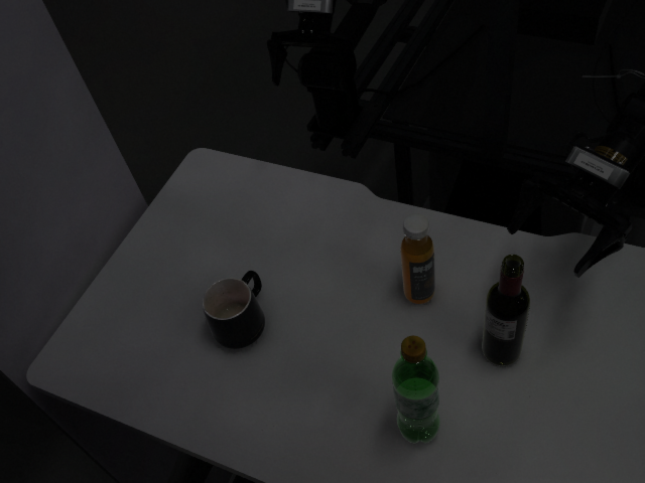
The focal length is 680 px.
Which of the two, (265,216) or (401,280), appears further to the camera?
(265,216)

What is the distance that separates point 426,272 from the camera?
3.540 feet

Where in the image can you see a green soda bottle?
(412, 414)

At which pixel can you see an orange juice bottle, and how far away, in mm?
(418, 282), 1096 mm

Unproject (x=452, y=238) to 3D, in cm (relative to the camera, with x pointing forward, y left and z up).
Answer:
(122.9, -23.4, 0.5)

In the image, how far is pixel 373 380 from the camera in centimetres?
107.7

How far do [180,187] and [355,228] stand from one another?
0.389 meters

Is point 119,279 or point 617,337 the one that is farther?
point 119,279

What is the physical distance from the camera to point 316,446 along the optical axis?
102.3cm

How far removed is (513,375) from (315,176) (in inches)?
22.09

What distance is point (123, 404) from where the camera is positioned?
111.3cm

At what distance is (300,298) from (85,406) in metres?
0.399

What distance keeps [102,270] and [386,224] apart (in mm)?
547

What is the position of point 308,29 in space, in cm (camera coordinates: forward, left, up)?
(115.2, 2.3, 35.9)

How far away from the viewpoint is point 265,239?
4.228 feet

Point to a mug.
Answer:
(226,305)

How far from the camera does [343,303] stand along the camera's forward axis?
1.176 m

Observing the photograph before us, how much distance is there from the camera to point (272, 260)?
4.121 ft

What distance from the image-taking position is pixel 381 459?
99.7 cm

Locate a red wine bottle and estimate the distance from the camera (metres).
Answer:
[500, 352], 1.024 metres

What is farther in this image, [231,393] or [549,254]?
[549,254]
